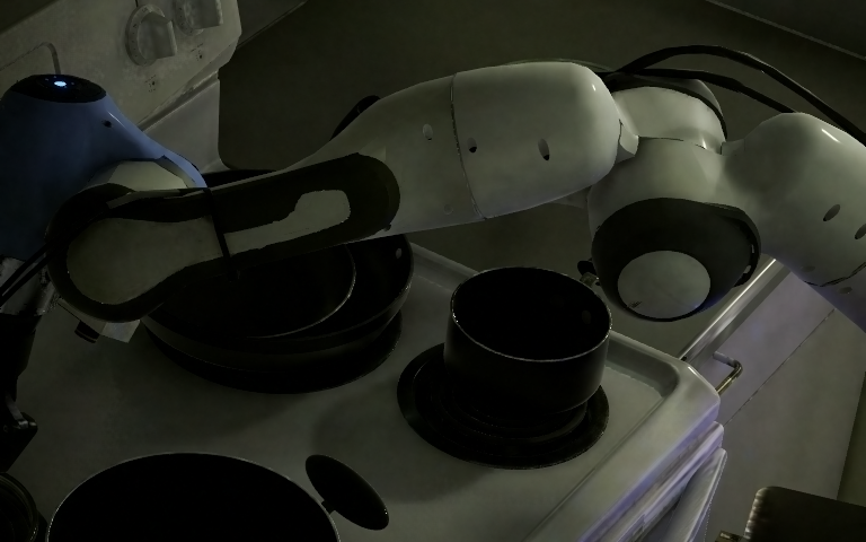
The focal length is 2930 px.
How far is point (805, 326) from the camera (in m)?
3.07
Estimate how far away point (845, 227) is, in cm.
216.8
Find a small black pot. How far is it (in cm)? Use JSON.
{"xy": [528, 341], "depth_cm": 266.1}
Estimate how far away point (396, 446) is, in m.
2.54
